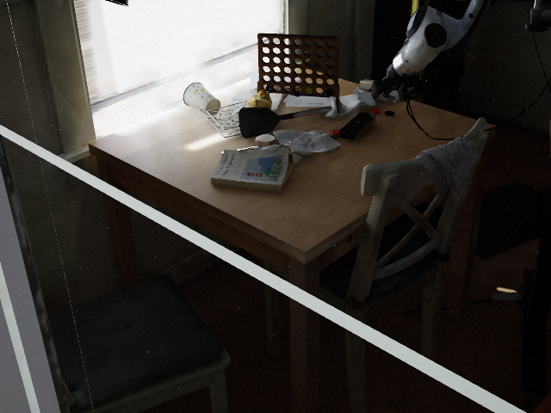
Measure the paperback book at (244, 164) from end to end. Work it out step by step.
Physical size ≈ 20.2 cm
Edge pixels: (219, 162), (291, 170)
Size in pixels = √((291 - 219)² + (170 - 162)²) = 72 px
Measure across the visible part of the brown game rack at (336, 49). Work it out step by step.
Physical size ≈ 25.9 cm
Edge pixels: (258, 72), (338, 76)
Size in pixels = √((338 - 258)² + (76 - 72)²) = 80 px
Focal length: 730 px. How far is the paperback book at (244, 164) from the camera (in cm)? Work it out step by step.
Depth = focal length · physical size / size in pixels = 730 · 20.2 / 72 = 204.8 cm
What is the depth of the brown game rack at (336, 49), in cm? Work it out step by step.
Depth = focal length · physical size / size in pixels = 730 · 25.9 / 80 = 236.3 cm
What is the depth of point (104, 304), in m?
1.967
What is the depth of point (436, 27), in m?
2.014
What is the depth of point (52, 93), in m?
2.134
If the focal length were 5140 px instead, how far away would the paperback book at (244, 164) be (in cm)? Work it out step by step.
Depth = focal length · physical size / size in pixels = 5140 · 20.2 / 72 = 1442.1 cm
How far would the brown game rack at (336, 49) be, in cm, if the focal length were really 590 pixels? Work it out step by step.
Depth = focal length · physical size / size in pixels = 590 · 25.9 / 80 = 191.0 cm
